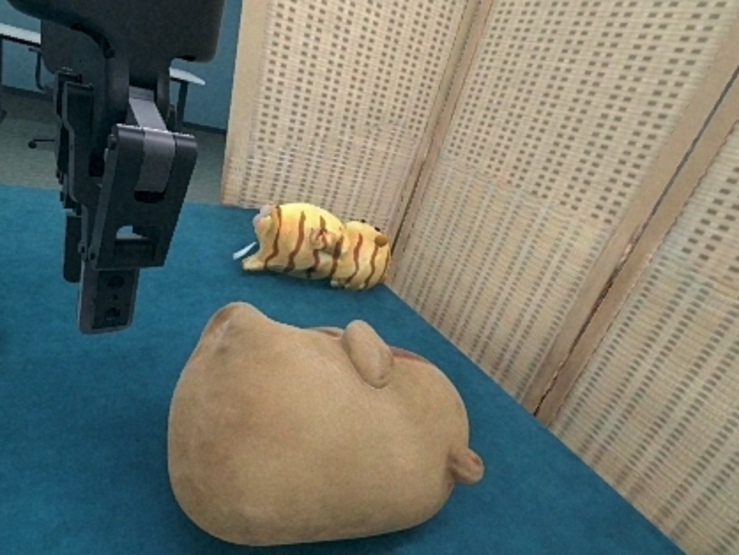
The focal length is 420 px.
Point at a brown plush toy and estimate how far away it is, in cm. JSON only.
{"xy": [250, 423], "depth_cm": 21.2}
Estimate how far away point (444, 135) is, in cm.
102.0
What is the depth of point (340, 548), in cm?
28.0
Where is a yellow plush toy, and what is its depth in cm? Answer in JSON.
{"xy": [299, 237], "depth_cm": 57.7}
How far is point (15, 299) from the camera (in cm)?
41.9
